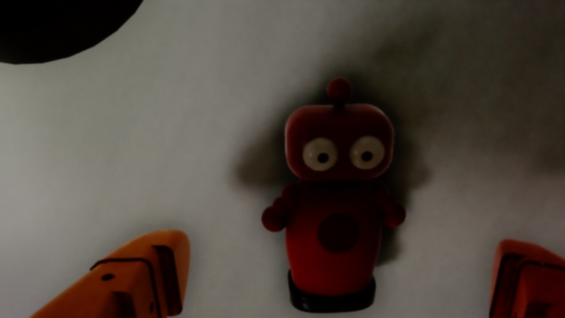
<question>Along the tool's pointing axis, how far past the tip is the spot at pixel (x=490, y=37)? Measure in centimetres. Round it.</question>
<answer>Approx. 2 cm.</answer>
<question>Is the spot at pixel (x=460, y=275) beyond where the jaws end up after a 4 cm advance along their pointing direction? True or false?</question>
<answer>False.</answer>
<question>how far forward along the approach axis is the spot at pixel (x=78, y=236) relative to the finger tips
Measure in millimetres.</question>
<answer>Approx. 14 mm.</answer>
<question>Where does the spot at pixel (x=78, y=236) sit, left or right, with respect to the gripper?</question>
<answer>Left.</answer>
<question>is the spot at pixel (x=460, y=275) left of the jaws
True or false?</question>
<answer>False.</answer>
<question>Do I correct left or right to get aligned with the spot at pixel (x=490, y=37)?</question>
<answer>Right.</answer>
